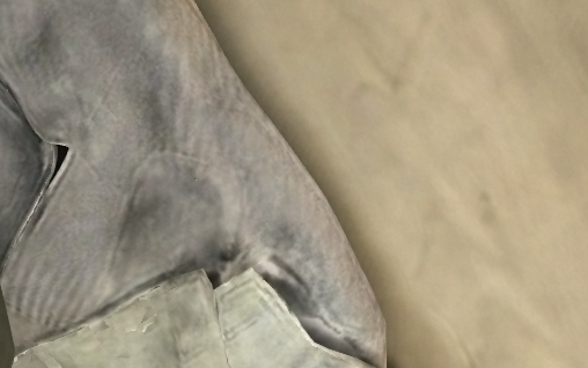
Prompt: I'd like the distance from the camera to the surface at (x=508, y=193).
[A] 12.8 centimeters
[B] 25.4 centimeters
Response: B

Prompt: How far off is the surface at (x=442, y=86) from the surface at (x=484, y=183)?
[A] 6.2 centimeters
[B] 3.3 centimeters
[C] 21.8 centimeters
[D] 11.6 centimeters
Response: B

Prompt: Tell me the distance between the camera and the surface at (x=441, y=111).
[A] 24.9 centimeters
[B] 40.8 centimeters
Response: A

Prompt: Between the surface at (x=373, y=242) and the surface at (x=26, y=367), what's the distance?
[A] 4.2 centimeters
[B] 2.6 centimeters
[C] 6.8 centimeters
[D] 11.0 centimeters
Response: D

